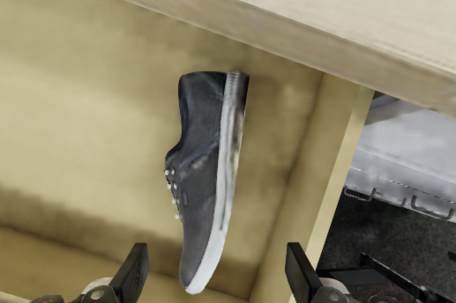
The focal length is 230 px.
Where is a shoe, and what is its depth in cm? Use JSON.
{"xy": [205, 97], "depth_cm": 22.8}
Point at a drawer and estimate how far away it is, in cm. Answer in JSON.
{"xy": [375, 164], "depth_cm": 37.5}
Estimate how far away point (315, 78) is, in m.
0.288
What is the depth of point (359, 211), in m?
1.010
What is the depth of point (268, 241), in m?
0.289
